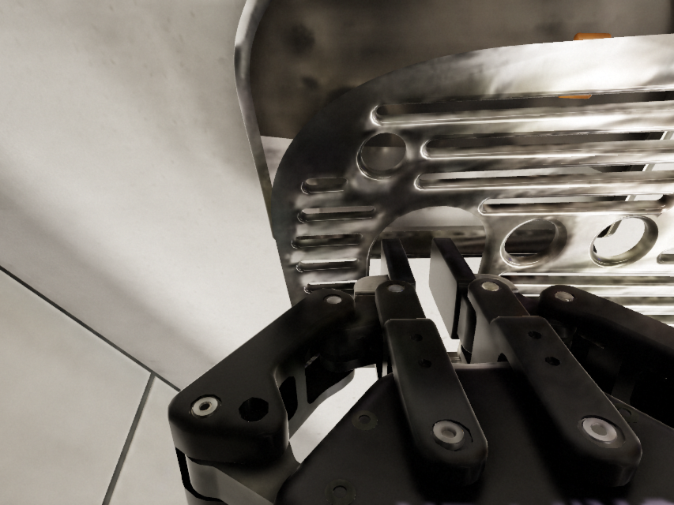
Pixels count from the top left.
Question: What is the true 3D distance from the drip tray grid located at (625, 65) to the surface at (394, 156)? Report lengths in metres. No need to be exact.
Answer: around 0.11 m

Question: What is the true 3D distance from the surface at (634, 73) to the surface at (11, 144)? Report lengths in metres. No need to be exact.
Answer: around 0.29 m

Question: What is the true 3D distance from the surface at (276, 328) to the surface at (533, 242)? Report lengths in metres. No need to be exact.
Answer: around 0.17 m

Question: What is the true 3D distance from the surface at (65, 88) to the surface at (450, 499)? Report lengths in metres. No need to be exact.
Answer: around 0.25 m

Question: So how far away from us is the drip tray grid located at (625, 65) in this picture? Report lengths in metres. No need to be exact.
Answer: around 0.11 m

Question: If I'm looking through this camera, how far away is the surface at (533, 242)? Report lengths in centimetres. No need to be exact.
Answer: around 23 cm

